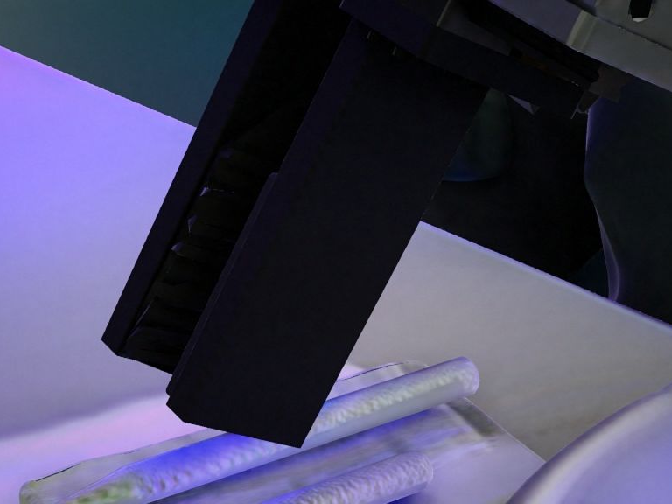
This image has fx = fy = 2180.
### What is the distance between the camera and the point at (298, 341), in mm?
395 millimetres.

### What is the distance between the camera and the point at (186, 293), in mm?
408 millimetres.

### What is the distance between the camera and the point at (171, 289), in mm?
406 millimetres.

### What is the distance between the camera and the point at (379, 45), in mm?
374 millimetres.

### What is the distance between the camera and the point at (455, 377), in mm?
444 millimetres.

